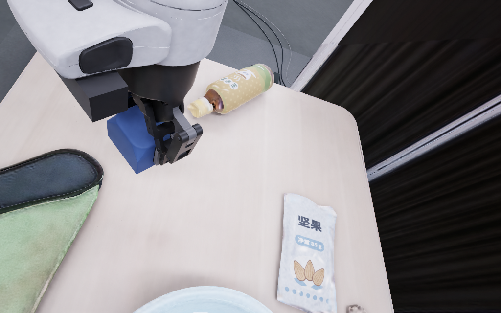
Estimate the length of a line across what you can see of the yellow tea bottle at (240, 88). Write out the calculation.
Physical size ≈ 6.5 cm
Edge pixels: (232, 73), (247, 101)
Size in pixels = sqrt((247 - 232)^2 + (101 - 73)^2) = 32 px
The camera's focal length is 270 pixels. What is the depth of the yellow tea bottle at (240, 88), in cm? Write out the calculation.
Depth = focal length * physical size / size in pixels = 270 * 6.5 / 32 = 54.8 cm
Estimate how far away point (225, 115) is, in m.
0.566
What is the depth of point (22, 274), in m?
0.308
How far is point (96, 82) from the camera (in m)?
0.170
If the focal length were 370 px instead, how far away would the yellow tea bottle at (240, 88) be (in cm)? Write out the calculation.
Depth = focal length * physical size / size in pixels = 370 * 6.5 / 32 = 75.2 cm
